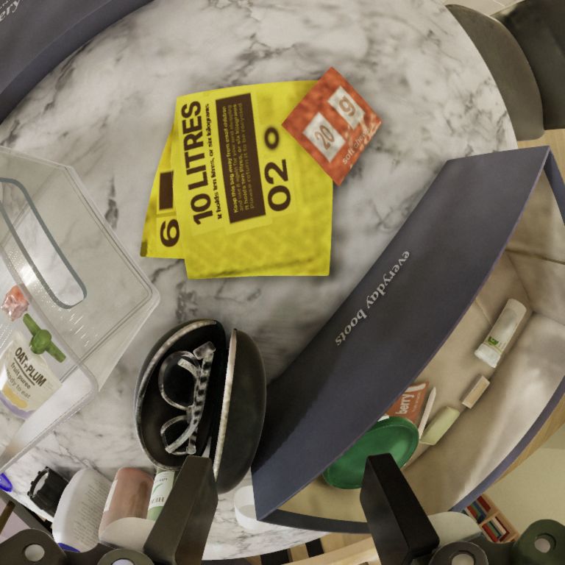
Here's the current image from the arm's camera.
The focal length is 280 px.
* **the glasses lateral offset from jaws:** left 77 mm
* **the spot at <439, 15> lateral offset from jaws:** right 174 mm
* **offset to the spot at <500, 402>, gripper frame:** right 282 mm; down 109 mm; forward 184 mm
